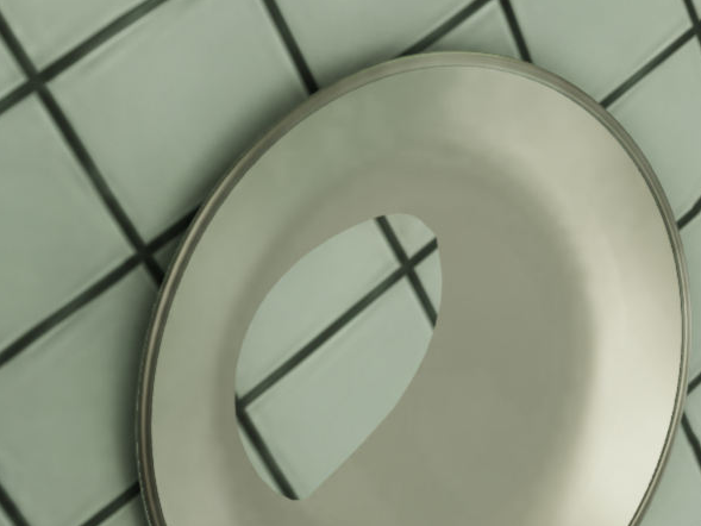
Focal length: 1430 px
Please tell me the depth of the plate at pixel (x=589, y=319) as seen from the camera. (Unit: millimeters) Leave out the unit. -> 319
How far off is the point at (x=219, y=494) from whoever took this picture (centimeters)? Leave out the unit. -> 27.5
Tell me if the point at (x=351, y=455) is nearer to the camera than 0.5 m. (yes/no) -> yes
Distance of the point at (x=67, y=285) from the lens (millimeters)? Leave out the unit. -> 256
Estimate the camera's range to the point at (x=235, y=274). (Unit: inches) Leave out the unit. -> 10.6
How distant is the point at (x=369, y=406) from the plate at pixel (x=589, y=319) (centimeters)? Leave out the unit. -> 5.8
